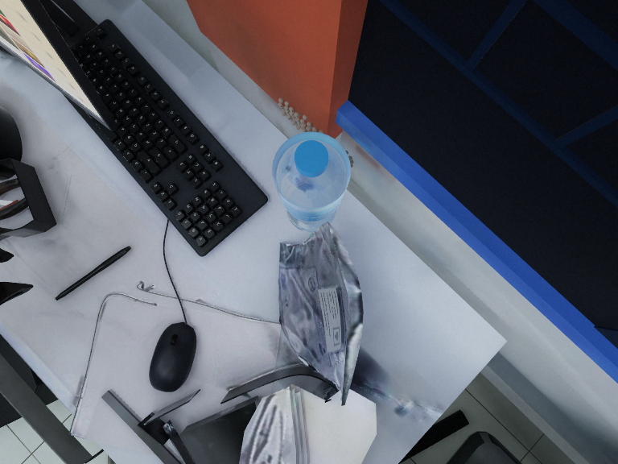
* **nearer of point (341, 317) and the black mouse at (172, 376):** point (341, 317)
* **closer: the silver bag at (332, 284) or the black keyboard at (199, 205):** silver bag
* **point (80, 48) depth estimate (cm):** 62.6
* **depth at point (12, 234) (cm):** 57.3
* **depth at point (237, 180) (cm):** 60.3
